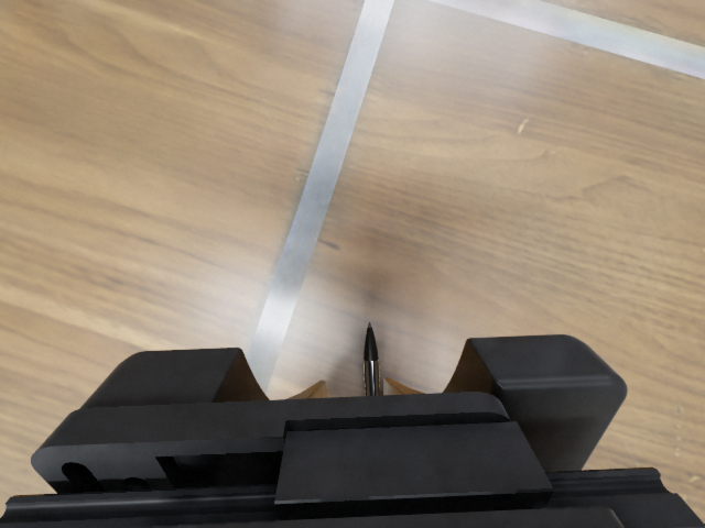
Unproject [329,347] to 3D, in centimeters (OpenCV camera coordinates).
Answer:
(-1.3, 4.6, 16.2)

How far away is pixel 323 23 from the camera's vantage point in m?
0.168

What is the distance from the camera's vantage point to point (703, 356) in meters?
0.162

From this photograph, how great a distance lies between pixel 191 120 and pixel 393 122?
11.5 centimetres

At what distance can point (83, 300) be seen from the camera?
162 mm

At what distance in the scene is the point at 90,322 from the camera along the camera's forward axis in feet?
0.532

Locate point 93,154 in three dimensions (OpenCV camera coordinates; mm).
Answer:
(-146, -62, 165)

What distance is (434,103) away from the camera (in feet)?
0.546

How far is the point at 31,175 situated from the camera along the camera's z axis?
0.165 metres

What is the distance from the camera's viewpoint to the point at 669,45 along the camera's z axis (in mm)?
168

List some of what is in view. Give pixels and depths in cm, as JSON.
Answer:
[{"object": "dark pen", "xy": [375, 381], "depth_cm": 15.4}]

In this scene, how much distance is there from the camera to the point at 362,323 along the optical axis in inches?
6.39

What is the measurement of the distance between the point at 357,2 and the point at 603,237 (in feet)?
0.634

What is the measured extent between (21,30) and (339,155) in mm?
196

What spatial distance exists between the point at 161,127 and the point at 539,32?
0.222 m
